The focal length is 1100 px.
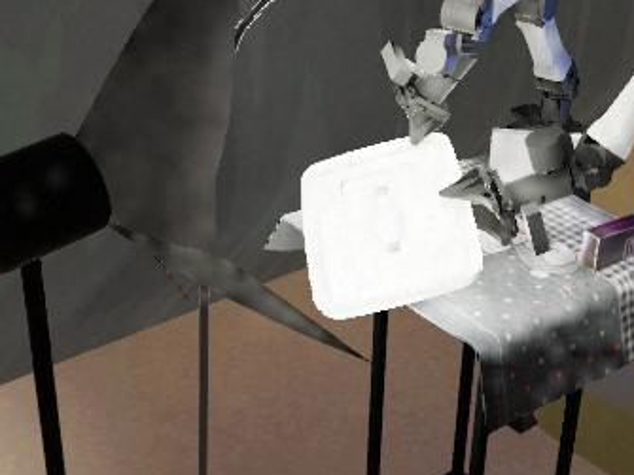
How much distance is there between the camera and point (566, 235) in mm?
1894

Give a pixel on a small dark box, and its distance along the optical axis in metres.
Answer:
(598,239), 1.758 metres

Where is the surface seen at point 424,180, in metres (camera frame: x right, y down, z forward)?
(0.185, -0.097, 1.881)

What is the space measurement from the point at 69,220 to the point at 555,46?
1.21 m

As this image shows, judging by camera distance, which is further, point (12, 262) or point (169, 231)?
point (169, 231)

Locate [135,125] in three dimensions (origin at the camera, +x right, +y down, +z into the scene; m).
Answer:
(-0.240, -0.148, 1.471)

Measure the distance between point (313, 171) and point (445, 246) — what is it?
349mm

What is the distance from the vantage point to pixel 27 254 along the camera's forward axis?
1249mm

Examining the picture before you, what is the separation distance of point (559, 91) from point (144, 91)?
1.06 meters

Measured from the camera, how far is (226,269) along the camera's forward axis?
68.81 inches

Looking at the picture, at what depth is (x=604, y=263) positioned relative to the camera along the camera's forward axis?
5.883 feet

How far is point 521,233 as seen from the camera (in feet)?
6.22

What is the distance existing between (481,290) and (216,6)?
59.8 cm

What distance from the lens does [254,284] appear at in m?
1.75

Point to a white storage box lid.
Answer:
(396, 218)

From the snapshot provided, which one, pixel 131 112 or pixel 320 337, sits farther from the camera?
pixel 320 337

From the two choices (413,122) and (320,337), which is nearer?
(320,337)

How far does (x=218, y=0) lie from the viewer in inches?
61.74

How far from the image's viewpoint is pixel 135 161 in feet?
4.96
